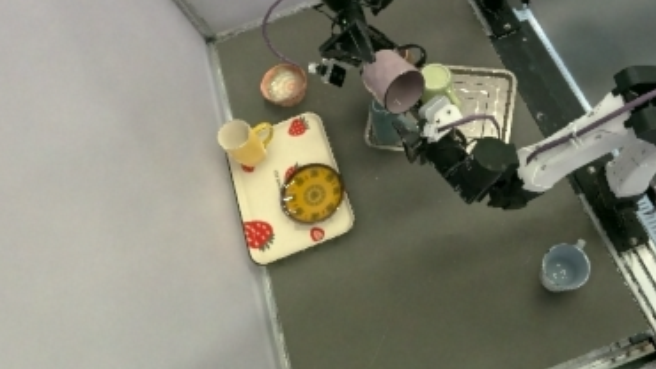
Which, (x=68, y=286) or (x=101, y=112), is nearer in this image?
(x=68, y=286)

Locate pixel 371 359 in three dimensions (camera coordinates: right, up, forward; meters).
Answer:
(0.095, -0.360, 0.829)

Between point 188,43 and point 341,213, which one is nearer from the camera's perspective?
point 341,213

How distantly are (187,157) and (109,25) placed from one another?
259 mm

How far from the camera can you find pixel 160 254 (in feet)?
2.316

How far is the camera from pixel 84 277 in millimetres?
550

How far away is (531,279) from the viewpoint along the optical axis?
78.7cm

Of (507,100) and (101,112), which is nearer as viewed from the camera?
(101,112)

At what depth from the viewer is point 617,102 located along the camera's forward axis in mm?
465

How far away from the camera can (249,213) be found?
3.437 feet

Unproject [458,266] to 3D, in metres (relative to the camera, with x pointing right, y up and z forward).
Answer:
(0.284, -0.179, 0.845)

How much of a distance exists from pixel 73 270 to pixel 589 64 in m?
1.079

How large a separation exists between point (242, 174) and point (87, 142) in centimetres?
45.4

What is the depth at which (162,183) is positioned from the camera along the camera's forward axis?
80.0 cm

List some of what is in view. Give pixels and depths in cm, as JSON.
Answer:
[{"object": "purple mug", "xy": [389, 71], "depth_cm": 72.6}, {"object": "white strawberry tray", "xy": [288, 149], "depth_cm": 108.9}, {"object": "yellow brown patterned plate", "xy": [323, 190], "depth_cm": 100.6}]

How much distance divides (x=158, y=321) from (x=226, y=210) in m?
0.396

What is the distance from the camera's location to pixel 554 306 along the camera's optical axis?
0.753 metres

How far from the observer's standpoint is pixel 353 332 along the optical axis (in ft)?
2.829
